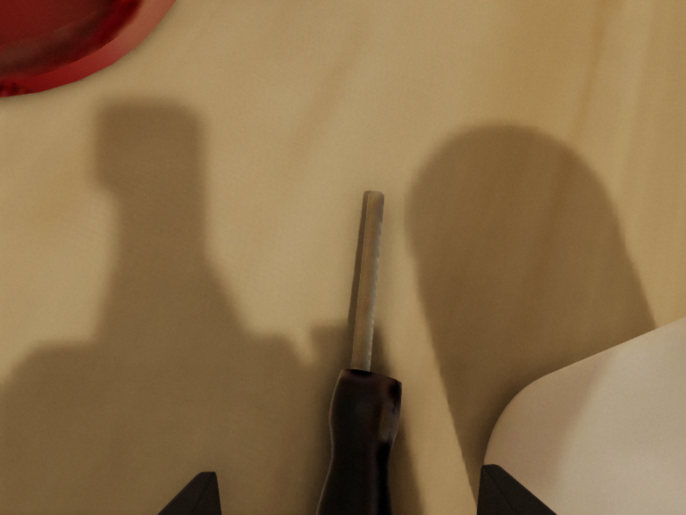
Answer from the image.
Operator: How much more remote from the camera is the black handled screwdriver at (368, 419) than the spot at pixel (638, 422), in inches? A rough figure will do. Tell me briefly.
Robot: Just about 2 in.
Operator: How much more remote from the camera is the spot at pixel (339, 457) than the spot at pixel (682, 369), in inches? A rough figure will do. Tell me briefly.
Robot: Just about 2 in.
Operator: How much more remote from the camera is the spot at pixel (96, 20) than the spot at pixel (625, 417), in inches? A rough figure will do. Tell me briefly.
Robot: Just about 3 in.
